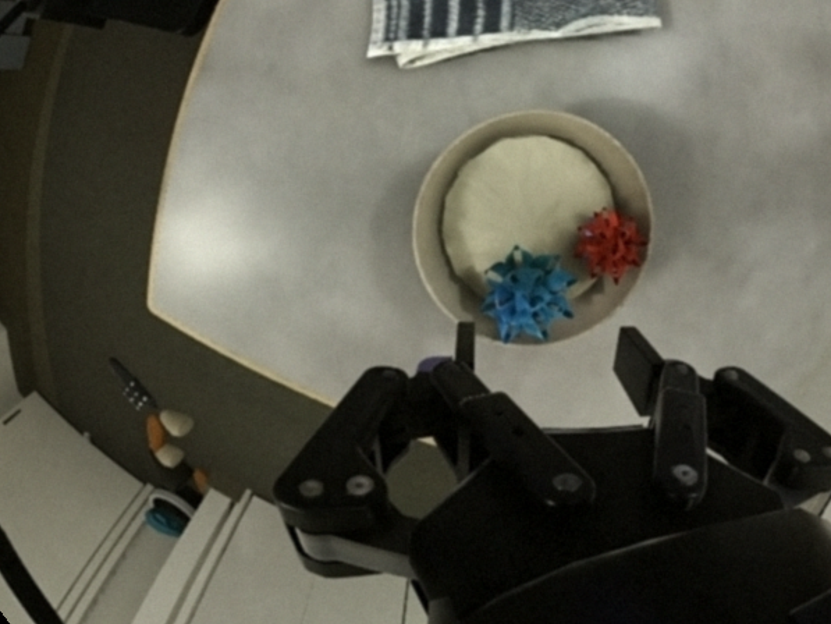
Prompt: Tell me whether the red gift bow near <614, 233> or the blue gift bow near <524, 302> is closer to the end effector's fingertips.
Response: Closest is the blue gift bow.

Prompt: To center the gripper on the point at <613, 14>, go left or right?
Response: Right, no doubt.

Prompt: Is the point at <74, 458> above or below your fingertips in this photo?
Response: The point at <74, 458> appears below the fingertips in the photo.

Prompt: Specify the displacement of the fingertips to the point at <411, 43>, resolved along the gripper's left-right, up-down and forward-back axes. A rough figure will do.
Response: 0.08m to the left, 0.16m up and 0.13m forward from the fingertips.

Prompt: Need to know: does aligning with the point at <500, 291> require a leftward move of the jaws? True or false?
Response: true

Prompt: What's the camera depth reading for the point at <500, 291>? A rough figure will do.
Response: 0.24m or so.

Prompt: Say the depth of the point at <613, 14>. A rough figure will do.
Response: 0.24m.

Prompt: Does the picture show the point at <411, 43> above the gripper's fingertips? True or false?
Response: True.

